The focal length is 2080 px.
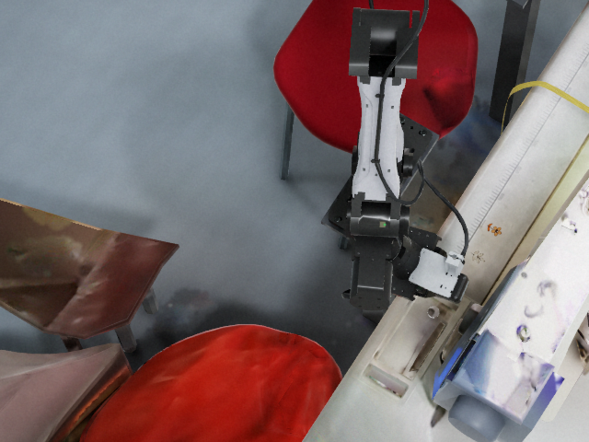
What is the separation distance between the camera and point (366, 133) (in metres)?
2.789

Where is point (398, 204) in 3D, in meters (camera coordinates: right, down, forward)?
(0.141, -0.022, 2.827)

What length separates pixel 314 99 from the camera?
3.505m

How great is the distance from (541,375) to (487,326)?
0.326 ft

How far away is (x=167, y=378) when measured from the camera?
354.5 centimetres

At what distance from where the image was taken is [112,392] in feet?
12.170

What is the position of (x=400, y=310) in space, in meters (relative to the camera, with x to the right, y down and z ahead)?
(0.157, 0.132, 3.074)

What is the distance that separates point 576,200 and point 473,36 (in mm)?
709

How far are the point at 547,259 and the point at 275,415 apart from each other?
2.456ft

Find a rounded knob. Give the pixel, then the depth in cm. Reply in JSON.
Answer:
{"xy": [467, 417], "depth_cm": 281.8}

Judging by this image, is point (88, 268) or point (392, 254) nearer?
point (392, 254)

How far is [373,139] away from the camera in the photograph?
2.790 m

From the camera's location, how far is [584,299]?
2850mm

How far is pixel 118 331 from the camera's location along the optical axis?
367.6cm

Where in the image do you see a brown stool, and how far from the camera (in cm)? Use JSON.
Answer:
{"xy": [94, 283], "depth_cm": 353.7}

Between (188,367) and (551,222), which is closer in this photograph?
(551,222)

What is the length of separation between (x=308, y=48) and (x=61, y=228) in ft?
1.720

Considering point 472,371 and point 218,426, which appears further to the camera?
point 218,426

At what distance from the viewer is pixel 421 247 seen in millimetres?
2985
